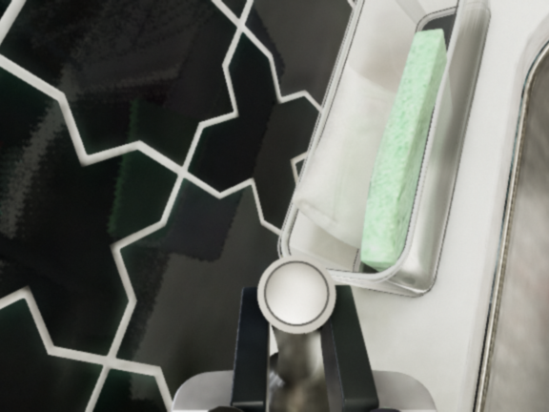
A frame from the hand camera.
Which is at a greater distance from the camera, point [30, 266] or point [122, 257]? Use a full sentence.
Of point [30, 266] and point [122, 257], the one with the larger depth is point [122, 257].

If you measured straight from point [50, 255] to point [48, 102] with a ruler, what would you get? Use a full sentence.
Point [50, 255] and point [48, 102] are 3 inches apart.

Point [122, 257] from point [517, 156], distance? Use a full sentence.
From point [122, 257] to point [517, 156] it is 9 inches.

Of point [50, 255] and point [495, 371], which one is farther from the camera? Use a full sentence.
Of point [495, 371] and point [50, 255], the one with the larger depth is point [495, 371].

Depth reading at point [517, 156]? Use a full sentence.
Looking through the camera, point [517, 156] is about 10 inches away.

Tell me how far into the scene point [35, 196] sits, measured from the camera. Use a full sentence.
The distance from the camera to point [35, 196] is 8 inches.

How long would a straight line from point [35, 196] to point [495, 371] be? Use a full sentence.
The real-world distance between point [35, 196] and point [495, 371] is approximately 10 inches.

